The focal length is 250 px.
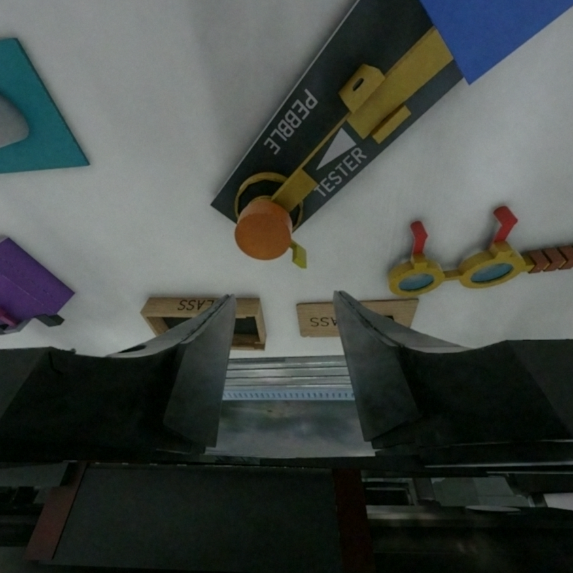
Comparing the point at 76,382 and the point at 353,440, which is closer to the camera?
the point at 76,382

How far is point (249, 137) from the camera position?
0.176 metres

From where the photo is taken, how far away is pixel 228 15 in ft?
0.434

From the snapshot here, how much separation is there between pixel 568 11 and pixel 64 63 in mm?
289

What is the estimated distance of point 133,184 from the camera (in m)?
0.205

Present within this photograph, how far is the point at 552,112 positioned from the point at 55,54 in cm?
31.6

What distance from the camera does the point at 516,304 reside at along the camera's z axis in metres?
0.286

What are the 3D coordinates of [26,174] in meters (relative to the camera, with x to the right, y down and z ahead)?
(-0.224, -0.097, 0.202)

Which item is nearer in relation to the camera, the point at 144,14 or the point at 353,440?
the point at 144,14

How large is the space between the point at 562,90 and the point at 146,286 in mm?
381

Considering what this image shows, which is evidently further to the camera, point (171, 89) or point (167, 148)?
point (167, 148)

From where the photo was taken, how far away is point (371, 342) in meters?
0.089

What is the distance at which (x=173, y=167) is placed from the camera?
19.4 cm

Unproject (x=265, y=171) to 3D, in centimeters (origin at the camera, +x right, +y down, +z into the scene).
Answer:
(-1.6, -8.5, 18.0)

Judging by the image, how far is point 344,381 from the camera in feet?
1.424

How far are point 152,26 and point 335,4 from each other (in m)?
0.105

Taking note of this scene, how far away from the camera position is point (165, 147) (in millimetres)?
183

